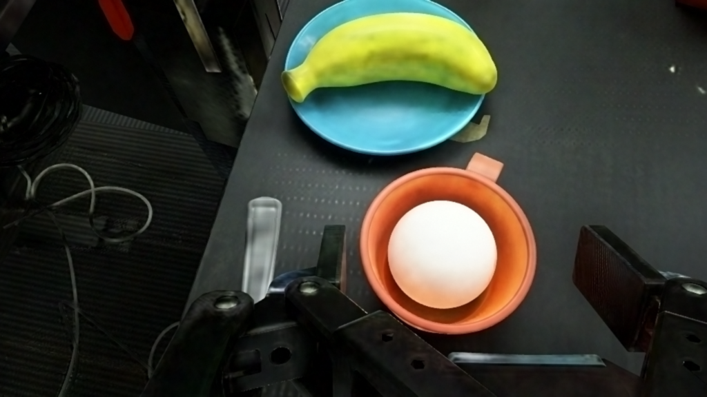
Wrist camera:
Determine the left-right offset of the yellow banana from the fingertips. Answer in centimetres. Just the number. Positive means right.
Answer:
-0.9
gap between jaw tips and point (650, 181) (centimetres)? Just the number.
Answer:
10.8
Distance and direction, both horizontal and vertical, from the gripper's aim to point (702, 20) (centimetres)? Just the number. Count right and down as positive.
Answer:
[14.5, -7.2]
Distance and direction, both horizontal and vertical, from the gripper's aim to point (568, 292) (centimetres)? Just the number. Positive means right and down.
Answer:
[5.1, 3.1]
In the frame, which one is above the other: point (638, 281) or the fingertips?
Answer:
the fingertips
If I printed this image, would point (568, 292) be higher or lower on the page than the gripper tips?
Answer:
lower
